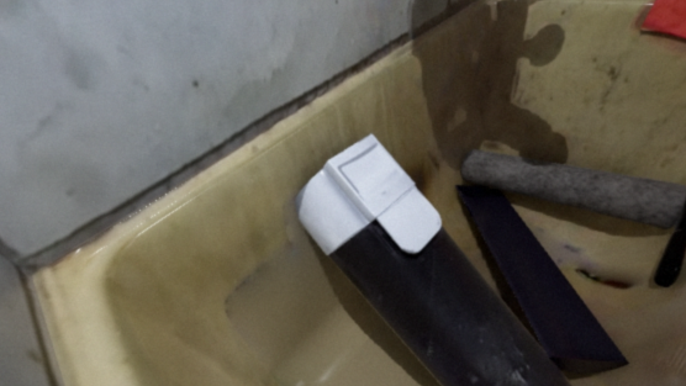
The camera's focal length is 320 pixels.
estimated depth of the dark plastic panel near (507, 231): 0.471 m
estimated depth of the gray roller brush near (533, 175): 0.459 m
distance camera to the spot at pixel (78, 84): 0.155 m
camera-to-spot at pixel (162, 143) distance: 0.197 m
